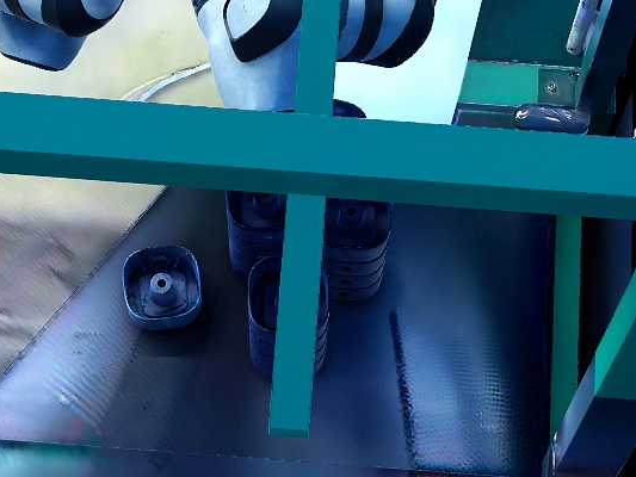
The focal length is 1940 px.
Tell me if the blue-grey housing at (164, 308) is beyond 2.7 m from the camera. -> no
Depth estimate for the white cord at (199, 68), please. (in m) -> about 2.16 m
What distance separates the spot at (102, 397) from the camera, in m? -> about 2.05 m
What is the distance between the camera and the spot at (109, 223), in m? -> about 2.11 m
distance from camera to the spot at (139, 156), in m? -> about 1.21 m
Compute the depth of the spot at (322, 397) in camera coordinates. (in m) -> about 2.05 m
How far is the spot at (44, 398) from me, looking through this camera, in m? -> about 2.05 m
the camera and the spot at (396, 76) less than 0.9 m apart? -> no
